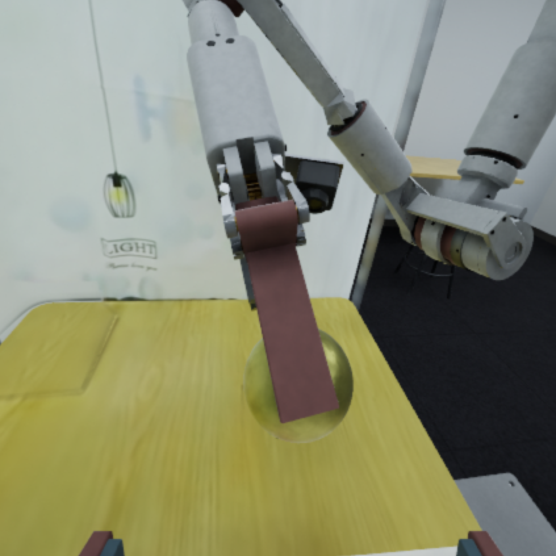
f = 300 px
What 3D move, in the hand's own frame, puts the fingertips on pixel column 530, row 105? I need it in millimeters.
right: 254 millimeters, up: 176 millimeters, forward: 265 millimeters

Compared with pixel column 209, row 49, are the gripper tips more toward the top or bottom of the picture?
bottom

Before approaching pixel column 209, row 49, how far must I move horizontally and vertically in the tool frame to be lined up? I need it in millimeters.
left: 43 millimeters, up: 168 millimeters

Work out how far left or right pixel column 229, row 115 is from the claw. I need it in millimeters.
left: 28 millimeters

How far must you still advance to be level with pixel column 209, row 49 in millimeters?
122 millimeters

